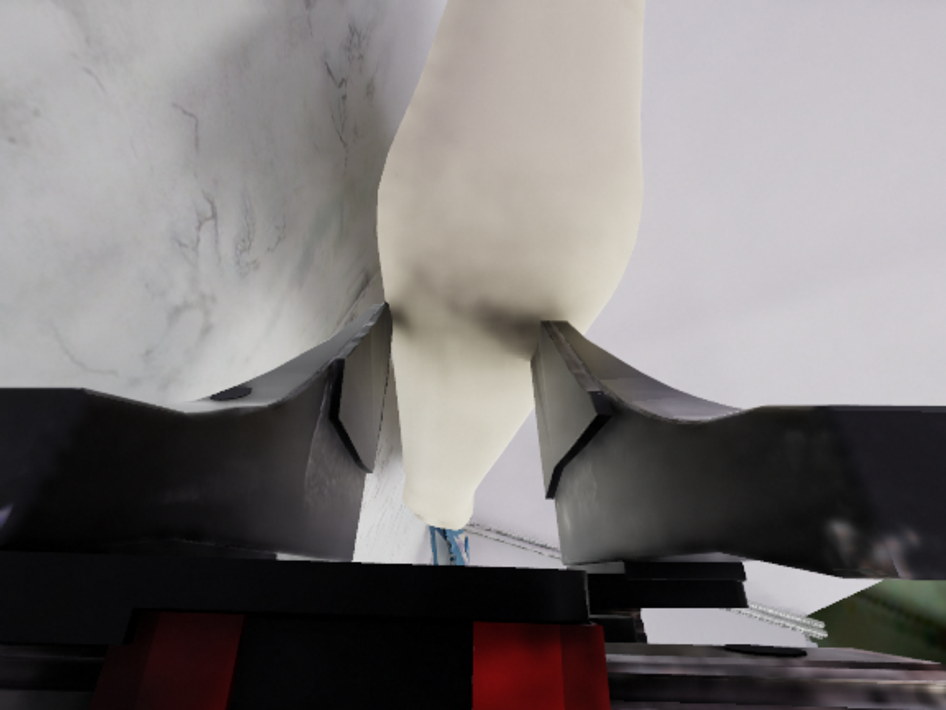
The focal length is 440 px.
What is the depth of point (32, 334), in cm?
11.9
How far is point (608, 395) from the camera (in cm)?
7.7
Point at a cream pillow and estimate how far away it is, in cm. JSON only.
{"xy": [555, 84], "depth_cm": 11.5}
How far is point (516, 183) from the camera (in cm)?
10.1
